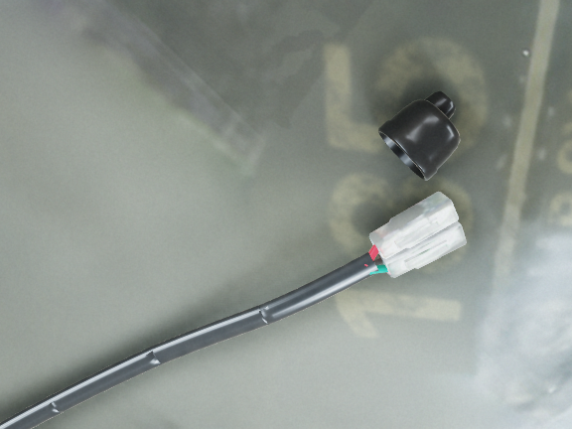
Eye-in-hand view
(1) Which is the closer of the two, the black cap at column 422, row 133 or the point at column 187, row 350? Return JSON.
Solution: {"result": "black cap at column 422, row 133"}
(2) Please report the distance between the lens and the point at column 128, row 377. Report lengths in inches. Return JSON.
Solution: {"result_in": 8.4}
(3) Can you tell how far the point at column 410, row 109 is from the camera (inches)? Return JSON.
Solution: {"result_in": 7.1}
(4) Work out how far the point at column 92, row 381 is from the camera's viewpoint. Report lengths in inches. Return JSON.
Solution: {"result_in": 8.4}
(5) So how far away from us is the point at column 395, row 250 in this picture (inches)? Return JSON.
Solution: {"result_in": 7.8}
